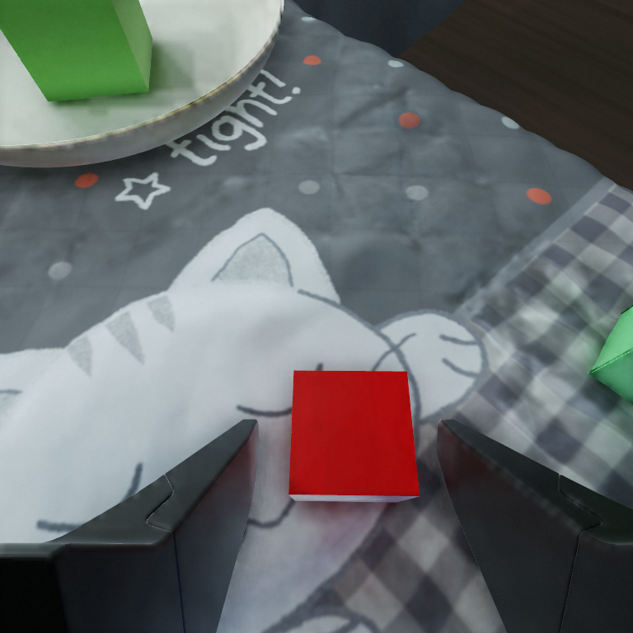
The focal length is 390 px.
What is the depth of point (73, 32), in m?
0.17
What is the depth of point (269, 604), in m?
0.10
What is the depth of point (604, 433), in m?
0.12
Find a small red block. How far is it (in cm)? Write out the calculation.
Location: (377, 464)
Edges: (353, 501), (355, 370)
Size in pixels = √((355 − 353)² + (501 − 370)²) = 131 px
Actual size ≈ 3.2 cm
Distance from the camera = focal length × actual size / size in pixels = 390 × 3.2 / 131 = 9.5 cm
